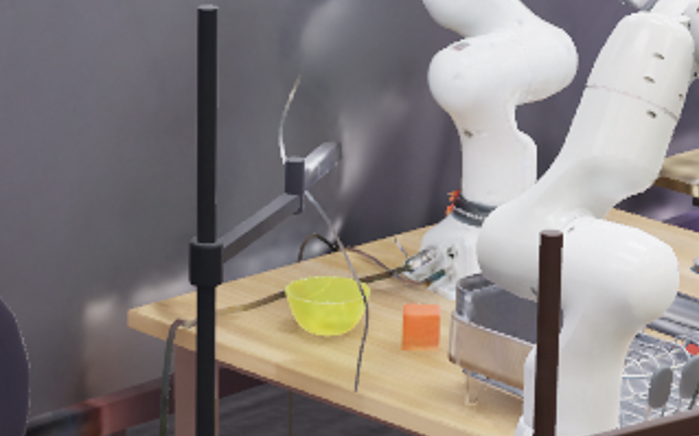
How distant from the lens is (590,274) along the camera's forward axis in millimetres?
3801

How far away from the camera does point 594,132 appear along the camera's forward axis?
3853mm

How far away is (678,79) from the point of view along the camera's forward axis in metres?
3.87

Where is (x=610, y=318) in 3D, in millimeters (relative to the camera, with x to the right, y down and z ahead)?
(292, 113, 3811)

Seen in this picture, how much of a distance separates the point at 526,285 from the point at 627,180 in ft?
0.54

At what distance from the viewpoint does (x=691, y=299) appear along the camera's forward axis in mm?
4653

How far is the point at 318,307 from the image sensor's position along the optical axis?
4814 mm

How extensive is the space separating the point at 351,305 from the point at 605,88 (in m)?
1.04

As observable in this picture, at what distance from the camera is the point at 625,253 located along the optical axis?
379.1 centimetres

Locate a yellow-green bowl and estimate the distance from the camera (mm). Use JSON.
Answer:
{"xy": [329, 299], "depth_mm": 4924}

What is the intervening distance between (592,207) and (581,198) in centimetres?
2.7

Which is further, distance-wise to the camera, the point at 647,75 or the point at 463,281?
the point at 463,281

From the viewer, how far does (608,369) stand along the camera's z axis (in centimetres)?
386.7

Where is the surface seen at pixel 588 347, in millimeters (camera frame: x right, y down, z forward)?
(270, 146, 3840)

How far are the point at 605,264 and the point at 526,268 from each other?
0.350 feet

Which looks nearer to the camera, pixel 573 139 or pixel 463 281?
pixel 573 139

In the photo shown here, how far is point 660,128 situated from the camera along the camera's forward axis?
12.666 ft
